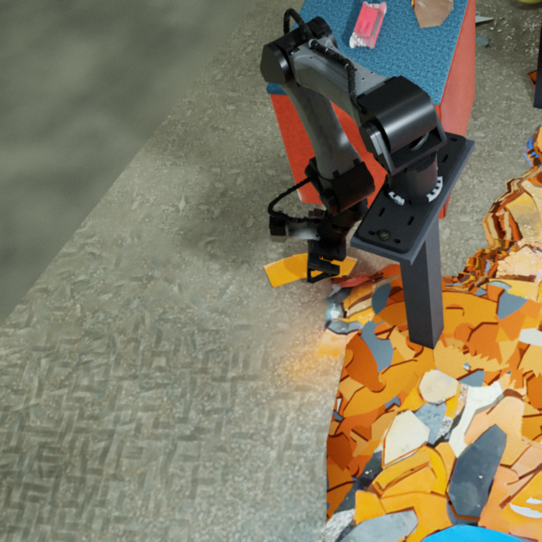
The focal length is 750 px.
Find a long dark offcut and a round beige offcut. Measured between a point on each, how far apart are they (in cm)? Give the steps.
Long dark offcut: pixel (482, 466), depth: about 115.1 cm
Round beige offcut: pixel (436, 386), depth: about 124.1 cm
Offset across the image: about 11.9 cm
Depth offset = 124.1 - 115.1 = 9.0 cm
Straight-line distance = sqrt(offset across the image^2 + depth offset^2) = sqrt(11.9^2 + 9.0^2) = 14.9 cm
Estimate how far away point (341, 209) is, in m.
1.23
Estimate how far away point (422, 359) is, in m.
1.28
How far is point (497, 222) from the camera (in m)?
1.42
